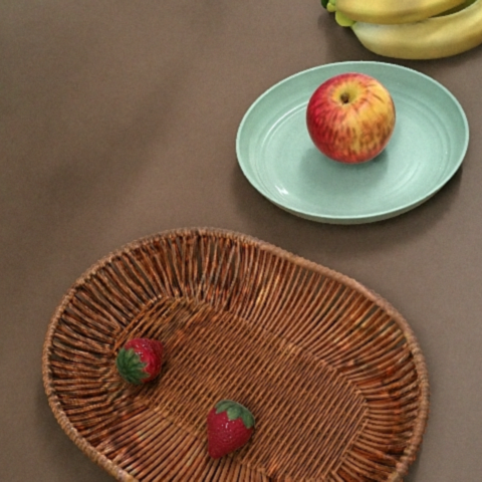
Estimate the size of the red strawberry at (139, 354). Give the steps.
True size ≈ 3.2 cm
Edge pixels: (139, 338), (139, 384)
Size in the image = 384 − 338 = 46 px
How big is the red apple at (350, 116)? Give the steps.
True size ≈ 7.5 cm
Edge pixels: (350, 72), (350, 163)
Size in the image = 163 − 72 = 91 px
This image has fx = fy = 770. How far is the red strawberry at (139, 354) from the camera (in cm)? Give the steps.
Depth = focal length × true size / size in the image = 770 × 3.2 / 46 = 53.6 cm
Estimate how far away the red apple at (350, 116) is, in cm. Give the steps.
Depth = focal length × true size / size in the image = 770 × 7.5 / 91 = 63.5 cm
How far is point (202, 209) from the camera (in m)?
0.668
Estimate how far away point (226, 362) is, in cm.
55.4
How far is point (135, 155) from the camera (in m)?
0.727
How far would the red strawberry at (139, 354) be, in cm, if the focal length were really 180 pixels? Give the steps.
Depth = focal length × true size / size in the image = 180 × 3.2 / 46 = 12.5 cm
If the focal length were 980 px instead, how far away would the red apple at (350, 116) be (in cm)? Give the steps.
Depth = focal length × true size / size in the image = 980 × 7.5 / 91 = 80.8 cm
